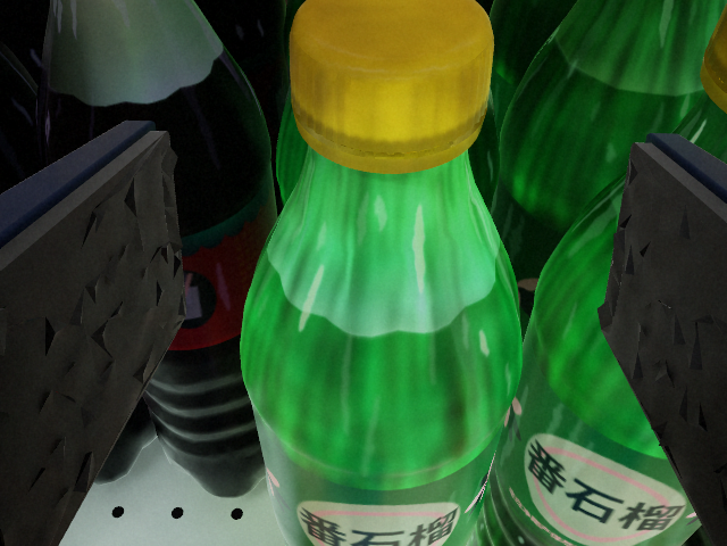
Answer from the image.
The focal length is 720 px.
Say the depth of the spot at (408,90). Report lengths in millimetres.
92 mm
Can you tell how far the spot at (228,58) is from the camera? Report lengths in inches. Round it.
7 in
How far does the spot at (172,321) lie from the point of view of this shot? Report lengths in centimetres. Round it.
9 cm
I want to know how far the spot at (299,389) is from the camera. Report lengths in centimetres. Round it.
13 cm
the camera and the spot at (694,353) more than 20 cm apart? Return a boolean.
False
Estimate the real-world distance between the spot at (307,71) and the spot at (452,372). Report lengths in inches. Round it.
2 in
